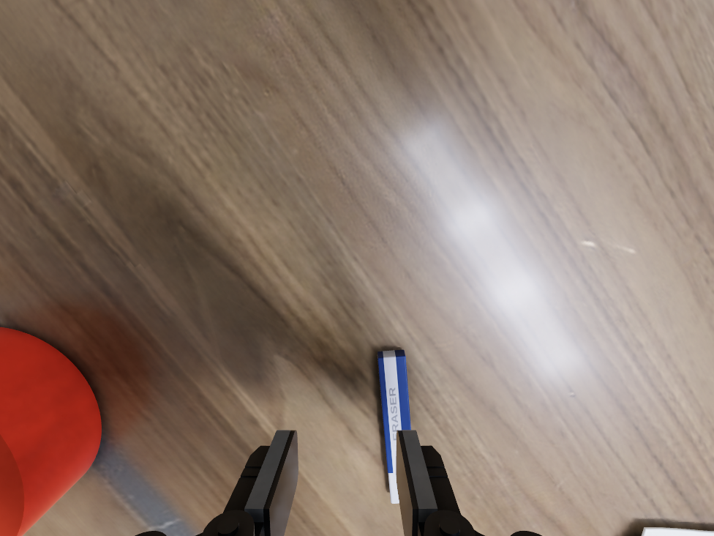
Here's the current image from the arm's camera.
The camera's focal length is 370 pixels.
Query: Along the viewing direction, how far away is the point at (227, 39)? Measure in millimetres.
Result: Close to 143 millimetres.
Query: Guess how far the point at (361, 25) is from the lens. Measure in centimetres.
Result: The point at (361, 25) sits about 14.1 centimetres away.
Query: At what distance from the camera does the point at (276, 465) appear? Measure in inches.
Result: 4.5 inches.
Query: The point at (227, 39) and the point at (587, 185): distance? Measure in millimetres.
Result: 157 millimetres or so.
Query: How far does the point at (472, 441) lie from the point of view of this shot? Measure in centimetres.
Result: Approximately 17.5 centimetres.
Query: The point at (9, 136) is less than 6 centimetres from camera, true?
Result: nope
